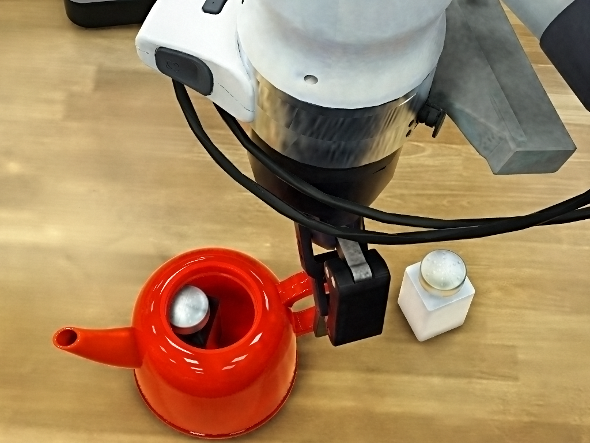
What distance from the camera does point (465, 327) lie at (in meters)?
0.77

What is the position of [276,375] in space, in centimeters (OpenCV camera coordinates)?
(-1.1, 9.5, 69.1)

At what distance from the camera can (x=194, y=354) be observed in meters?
0.66

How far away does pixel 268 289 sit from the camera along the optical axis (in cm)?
68.8

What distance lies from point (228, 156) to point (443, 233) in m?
0.38

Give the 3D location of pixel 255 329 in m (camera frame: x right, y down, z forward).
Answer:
(-0.024, 0.065, 0.673)

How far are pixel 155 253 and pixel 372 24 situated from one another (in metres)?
0.42

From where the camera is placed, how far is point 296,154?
1.603ft

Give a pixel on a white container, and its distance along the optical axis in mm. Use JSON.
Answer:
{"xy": [441, 310], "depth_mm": 728}

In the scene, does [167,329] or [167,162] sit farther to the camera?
[167,162]

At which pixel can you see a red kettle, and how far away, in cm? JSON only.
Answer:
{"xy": [262, 326], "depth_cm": 67.5}

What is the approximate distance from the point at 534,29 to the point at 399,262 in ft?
1.24

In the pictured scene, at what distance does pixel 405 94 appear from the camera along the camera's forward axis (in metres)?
0.46

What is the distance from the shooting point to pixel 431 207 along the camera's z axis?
2.684 ft

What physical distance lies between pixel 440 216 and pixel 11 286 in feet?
1.01

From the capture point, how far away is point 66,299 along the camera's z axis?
30.45 inches

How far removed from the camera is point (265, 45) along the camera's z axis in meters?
0.45

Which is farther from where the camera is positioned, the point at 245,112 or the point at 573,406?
the point at 573,406

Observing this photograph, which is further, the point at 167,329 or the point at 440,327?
the point at 440,327
